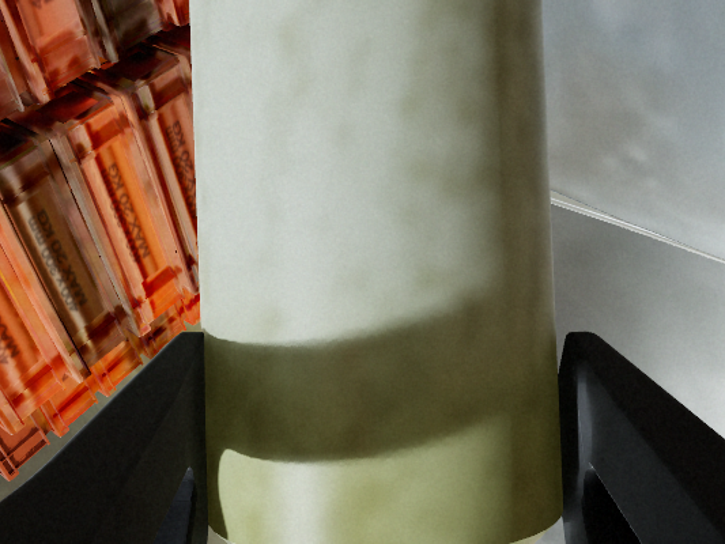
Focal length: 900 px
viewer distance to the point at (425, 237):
8.4 cm.
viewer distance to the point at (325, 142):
8.4 cm.
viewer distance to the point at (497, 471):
8.6 cm.
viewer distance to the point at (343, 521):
8.3 cm.
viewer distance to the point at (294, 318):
8.5 cm.
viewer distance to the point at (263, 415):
8.7 cm.
